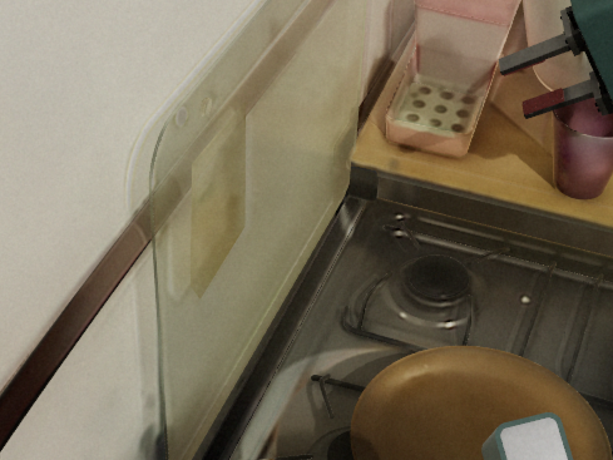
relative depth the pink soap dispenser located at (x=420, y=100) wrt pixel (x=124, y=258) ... 580mm.
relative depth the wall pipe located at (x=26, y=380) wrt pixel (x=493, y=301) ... -548mm.
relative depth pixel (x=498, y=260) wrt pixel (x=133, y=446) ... 335mm.
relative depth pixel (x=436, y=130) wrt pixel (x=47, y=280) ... 589mm.
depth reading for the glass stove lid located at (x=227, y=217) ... 992mm.
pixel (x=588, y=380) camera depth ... 1214mm.
